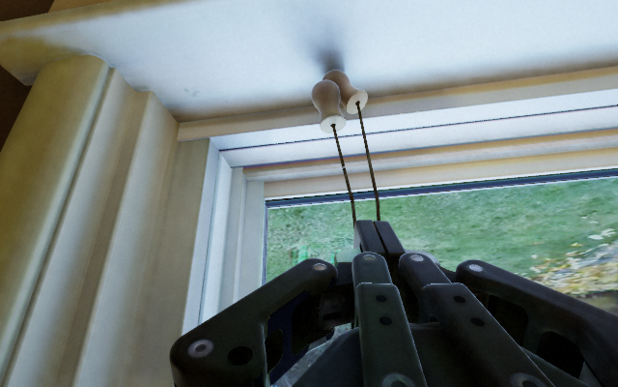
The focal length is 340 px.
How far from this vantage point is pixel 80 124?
19.1cm

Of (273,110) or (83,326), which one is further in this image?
(273,110)

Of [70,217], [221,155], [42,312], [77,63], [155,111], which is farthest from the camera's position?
[221,155]

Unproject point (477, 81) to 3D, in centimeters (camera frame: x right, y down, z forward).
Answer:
(11.6, -7.7, 23.7)

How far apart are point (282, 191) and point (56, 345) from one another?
17.8 cm

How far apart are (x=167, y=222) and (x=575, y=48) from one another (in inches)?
11.12

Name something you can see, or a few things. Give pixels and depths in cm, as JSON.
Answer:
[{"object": "blind pull cords", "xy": [337, 81], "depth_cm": 21.5}]

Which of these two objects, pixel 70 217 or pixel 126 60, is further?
pixel 126 60

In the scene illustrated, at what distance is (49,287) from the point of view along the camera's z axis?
0.16m

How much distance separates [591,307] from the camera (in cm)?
9.6

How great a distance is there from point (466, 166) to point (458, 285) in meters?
0.20

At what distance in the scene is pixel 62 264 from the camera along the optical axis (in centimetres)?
16.7

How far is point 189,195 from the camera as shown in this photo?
0.24 m

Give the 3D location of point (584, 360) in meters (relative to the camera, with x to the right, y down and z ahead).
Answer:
(0.072, 0.044, 0.090)

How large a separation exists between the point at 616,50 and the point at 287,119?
21.5cm

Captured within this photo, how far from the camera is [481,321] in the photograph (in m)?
0.08

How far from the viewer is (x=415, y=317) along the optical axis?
124mm

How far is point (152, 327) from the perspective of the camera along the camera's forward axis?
19.8 cm
